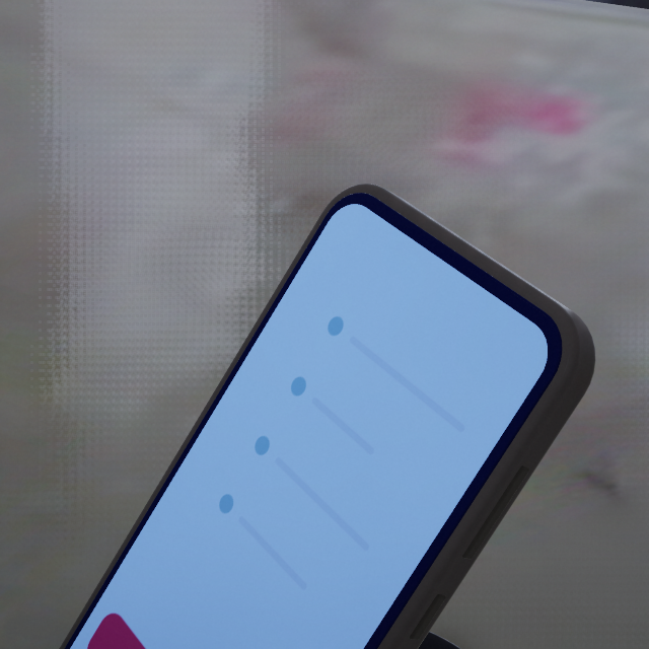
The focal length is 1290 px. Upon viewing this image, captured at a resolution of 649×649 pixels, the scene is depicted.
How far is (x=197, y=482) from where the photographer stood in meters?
0.301

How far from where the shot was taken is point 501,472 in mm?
251

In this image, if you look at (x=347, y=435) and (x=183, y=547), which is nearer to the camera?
(x=347, y=435)

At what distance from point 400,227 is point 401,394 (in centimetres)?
3.8

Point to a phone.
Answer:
[328, 509]

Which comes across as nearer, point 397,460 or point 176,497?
point 397,460

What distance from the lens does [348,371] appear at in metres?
0.280

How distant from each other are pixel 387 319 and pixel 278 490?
45 millimetres

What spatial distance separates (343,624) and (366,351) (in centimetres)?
5.8

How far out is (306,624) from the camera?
270 mm

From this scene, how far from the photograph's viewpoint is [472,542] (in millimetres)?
254

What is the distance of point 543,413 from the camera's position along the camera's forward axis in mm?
248

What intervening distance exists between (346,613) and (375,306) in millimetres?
65

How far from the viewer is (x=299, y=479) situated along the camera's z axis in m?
0.281

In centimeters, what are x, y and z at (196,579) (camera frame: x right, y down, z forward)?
(-2.9, 5.8, 29.3)

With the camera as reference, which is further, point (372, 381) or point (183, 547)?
point (183, 547)

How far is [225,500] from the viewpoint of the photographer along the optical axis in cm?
29.4

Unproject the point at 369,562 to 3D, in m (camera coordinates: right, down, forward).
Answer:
(0.009, 0.049, 0.264)
